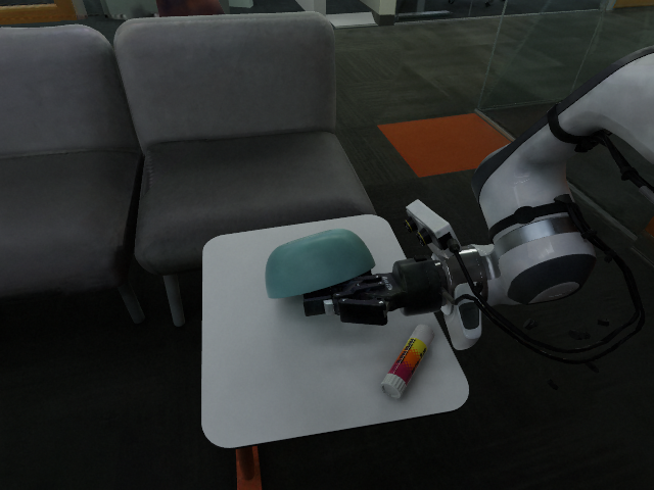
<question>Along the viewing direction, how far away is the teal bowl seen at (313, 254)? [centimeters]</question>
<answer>Looks like 57 cm.</answer>
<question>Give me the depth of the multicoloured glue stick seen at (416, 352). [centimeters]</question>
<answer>Around 58 cm.</answer>
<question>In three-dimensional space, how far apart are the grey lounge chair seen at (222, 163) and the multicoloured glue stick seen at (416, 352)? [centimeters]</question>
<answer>Around 97 cm, point to point.</answer>
